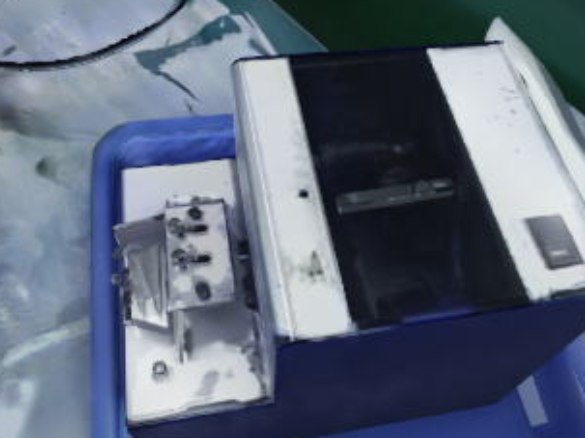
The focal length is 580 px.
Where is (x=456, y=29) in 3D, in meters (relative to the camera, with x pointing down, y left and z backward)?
(-0.160, -0.140, -0.486)

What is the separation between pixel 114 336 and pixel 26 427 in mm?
74

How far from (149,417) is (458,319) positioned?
4.84 inches

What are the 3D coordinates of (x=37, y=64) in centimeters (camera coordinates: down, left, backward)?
(-8.8, 14.5, -34.3)

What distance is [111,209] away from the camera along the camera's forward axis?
31.6 centimetres

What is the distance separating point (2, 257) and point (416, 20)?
362 mm

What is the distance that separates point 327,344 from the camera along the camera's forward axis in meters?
0.180

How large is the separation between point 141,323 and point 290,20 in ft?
1.059

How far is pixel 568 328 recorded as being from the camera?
0.213 m

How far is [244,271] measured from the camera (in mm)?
260

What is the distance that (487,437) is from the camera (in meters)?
0.302

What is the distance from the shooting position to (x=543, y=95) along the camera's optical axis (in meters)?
0.266

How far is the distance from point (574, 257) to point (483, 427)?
14.6 centimetres

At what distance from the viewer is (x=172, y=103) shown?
42.3 cm

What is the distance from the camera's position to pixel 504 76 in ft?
0.800

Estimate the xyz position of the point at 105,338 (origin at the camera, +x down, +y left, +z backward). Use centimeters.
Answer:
(5.6, 8.7, -27.8)

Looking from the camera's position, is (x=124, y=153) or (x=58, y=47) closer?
(x=124, y=153)

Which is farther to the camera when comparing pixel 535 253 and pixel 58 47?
pixel 58 47

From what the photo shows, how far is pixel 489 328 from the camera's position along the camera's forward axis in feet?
0.644

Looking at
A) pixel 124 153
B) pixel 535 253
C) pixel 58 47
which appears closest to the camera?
pixel 535 253

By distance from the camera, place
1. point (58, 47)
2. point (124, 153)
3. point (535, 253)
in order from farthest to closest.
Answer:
1. point (58, 47)
2. point (124, 153)
3. point (535, 253)

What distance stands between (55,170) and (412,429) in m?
0.271
